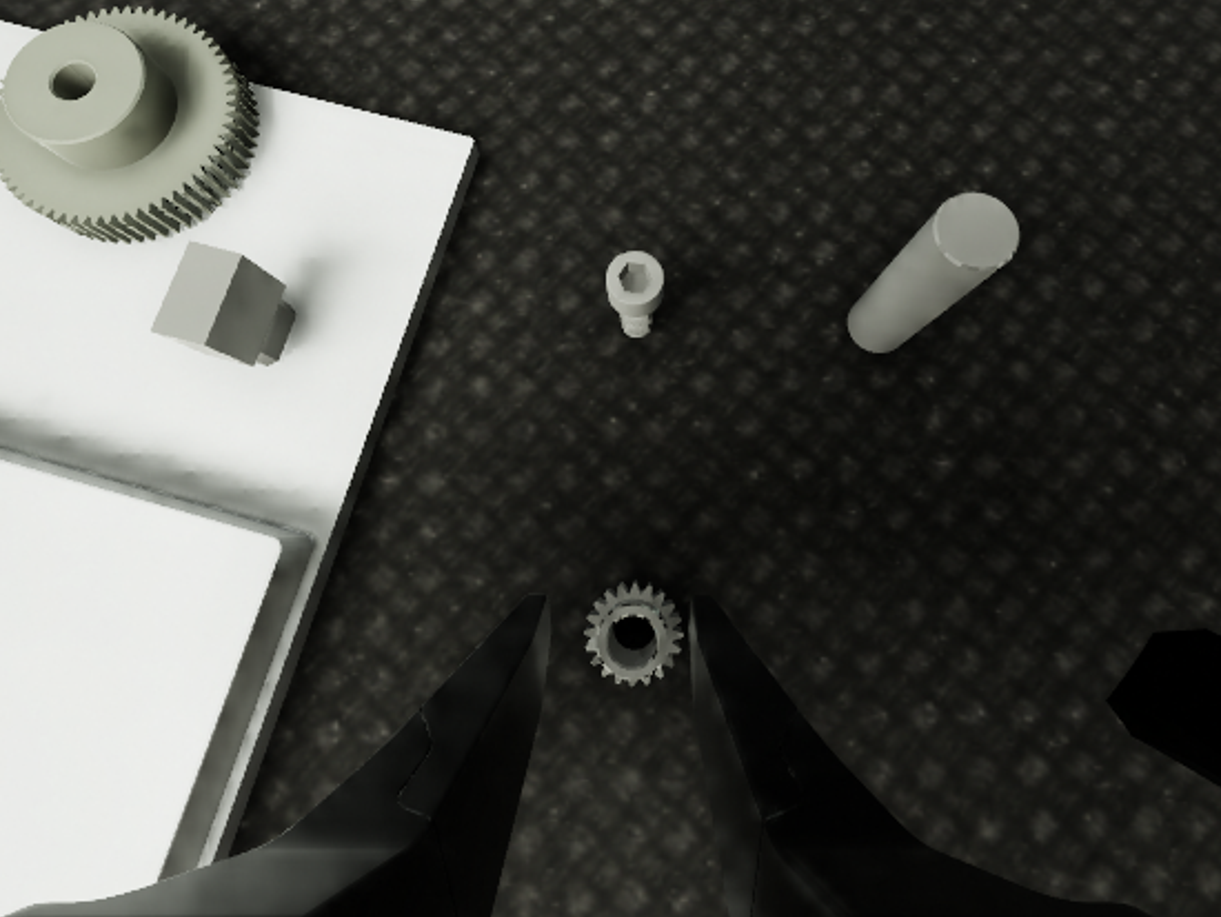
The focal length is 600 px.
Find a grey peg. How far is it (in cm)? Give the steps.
Position in the image: (960, 240)
Endpoints: (903, 246), (956, 299)
Span in pixels = √((956 − 903)² + (299 − 246)²) = 75 px
True span ≈ 1.5 cm
Depth = focal length × true span / span in pixels = 600 × 1.5 / 75 = 12.0 cm
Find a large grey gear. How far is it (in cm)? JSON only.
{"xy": [132, 114], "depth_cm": 14.1}
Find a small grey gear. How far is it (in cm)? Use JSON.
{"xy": [653, 660], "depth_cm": 12.4}
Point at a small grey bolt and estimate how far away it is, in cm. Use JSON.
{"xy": [640, 285], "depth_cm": 13.6}
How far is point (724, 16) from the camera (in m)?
0.177
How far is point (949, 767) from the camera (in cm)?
14.0
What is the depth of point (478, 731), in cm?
8.1
